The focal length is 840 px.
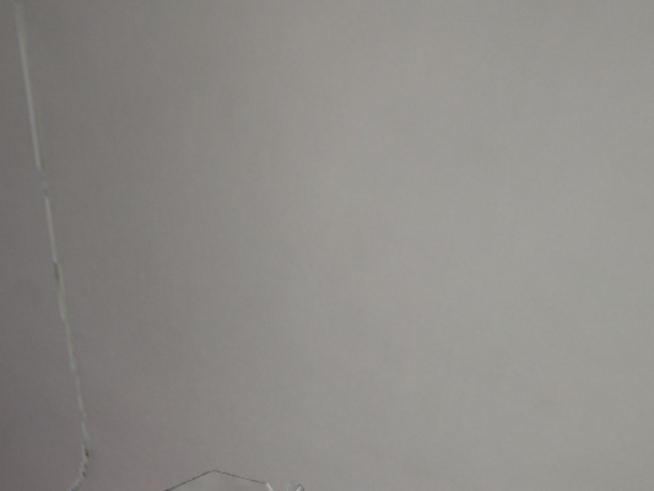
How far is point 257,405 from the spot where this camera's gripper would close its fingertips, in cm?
59.1

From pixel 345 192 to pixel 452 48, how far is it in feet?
0.402

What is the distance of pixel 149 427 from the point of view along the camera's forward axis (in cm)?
78.6

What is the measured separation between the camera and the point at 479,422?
58.0 cm

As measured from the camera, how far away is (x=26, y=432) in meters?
0.911

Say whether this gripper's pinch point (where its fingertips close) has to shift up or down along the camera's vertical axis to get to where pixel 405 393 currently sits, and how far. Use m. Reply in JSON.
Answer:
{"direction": "down", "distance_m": 0.067}

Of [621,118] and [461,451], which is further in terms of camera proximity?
[461,451]

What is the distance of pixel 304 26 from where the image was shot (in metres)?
0.486

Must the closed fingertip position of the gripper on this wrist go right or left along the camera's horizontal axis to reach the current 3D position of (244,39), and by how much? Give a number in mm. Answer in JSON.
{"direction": "left", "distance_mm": 36}

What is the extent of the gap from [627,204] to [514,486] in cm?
24.2

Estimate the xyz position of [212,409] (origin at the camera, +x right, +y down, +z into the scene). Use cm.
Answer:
(-9.8, 14.1, 72.2)

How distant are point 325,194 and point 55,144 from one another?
9.29 inches

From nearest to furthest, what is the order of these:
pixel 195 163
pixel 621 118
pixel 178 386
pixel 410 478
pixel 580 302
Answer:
1. pixel 621 118
2. pixel 580 302
3. pixel 195 163
4. pixel 410 478
5. pixel 178 386

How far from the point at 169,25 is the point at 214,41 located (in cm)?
3.4

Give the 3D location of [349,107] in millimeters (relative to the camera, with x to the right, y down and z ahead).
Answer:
(13, -82, 500)

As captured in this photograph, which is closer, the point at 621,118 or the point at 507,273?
the point at 621,118

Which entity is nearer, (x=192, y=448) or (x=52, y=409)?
(x=192, y=448)

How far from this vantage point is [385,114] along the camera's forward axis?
0.491 m

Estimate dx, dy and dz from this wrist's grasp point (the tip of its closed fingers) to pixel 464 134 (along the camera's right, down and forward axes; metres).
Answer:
(0.090, -0.100, 0.365)

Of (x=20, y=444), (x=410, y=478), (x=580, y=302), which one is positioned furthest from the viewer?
(x=20, y=444)

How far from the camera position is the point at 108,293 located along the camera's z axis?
71.0cm

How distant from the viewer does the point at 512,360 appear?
1.766ft

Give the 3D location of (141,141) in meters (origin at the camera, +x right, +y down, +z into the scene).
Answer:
(-0.132, -0.074, 0.598)

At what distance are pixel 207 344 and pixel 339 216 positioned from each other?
19.6 cm

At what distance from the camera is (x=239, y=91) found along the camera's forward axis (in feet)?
1.748

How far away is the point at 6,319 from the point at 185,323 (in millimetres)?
237

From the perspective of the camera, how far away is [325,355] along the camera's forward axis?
619mm
